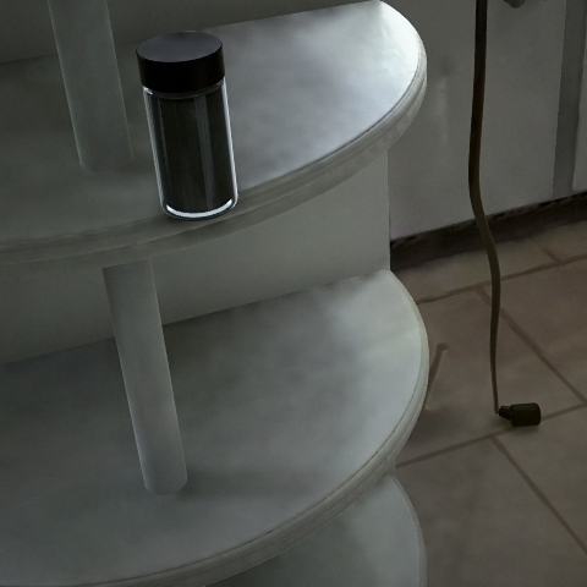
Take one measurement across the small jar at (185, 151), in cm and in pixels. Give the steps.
Real size ≈ 4.2 cm
Edge pixels: (152, 155), (232, 146)
Size in the image = √((232 - 152)² + (155 - 146)²) = 81 px
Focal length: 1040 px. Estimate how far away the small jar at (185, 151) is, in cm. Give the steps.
Distance from the camera = focal length × real size / size in the image = 1040 × 4.2 / 81 = 53.9 cm
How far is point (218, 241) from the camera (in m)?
0.932
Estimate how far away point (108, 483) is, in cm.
78.1
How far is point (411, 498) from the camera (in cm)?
123.3
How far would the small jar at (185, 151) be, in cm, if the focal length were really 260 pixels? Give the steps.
Distance from the camera = focal length × real size / size in the image = 260 × 4.2 / 81 = 13.5 cm
